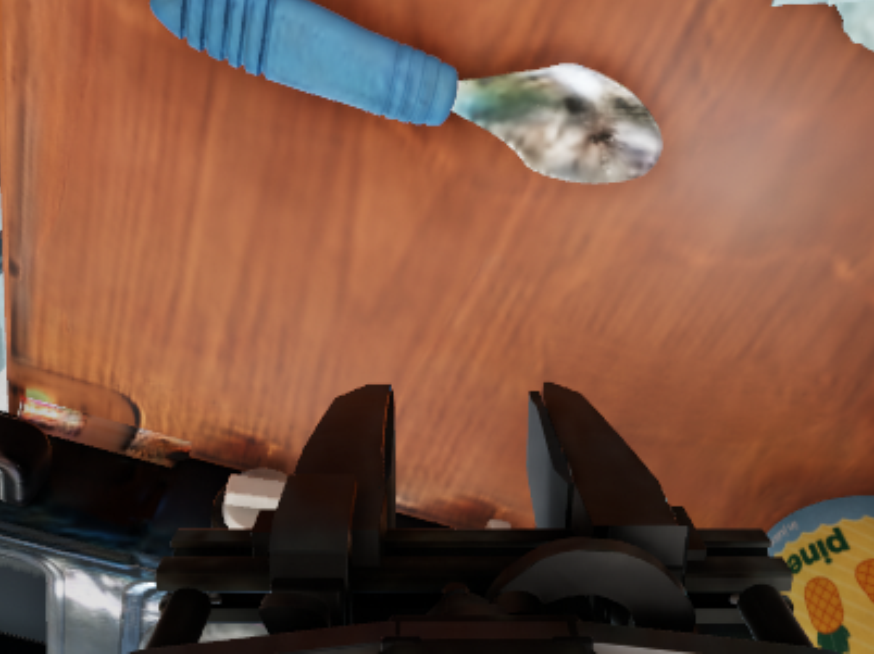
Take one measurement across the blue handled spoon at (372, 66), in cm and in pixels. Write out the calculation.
True size ≈ 13.5 cm
Opposite edges: (150, 2), (662, 149)
Size in pixels = √((662 − 150)² + (149 − 2)²) = 533 px
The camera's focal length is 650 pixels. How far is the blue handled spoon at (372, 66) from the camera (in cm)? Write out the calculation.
Distance from the camera = focal length × true size / size in pixels = 650 × 13.5 / 533 = 16.5 cm
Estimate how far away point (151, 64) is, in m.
0.180
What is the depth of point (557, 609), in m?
0.091
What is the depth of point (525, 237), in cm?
19.6
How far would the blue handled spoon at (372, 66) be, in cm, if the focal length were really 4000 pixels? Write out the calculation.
Distance from the camera = focal length × true size / size in pixels = 4000 × 13.5 / 533 = 101.3 cm
